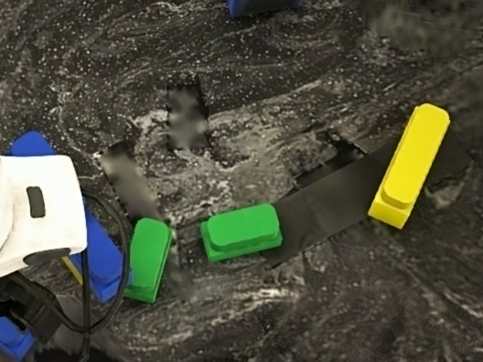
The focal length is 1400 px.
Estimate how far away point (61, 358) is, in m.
1.156
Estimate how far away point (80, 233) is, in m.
0.902
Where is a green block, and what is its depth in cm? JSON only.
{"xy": [237, 241], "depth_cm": 114.8}
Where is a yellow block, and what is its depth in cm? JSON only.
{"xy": [413, 156], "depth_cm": 115.0}
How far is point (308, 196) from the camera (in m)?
1.199
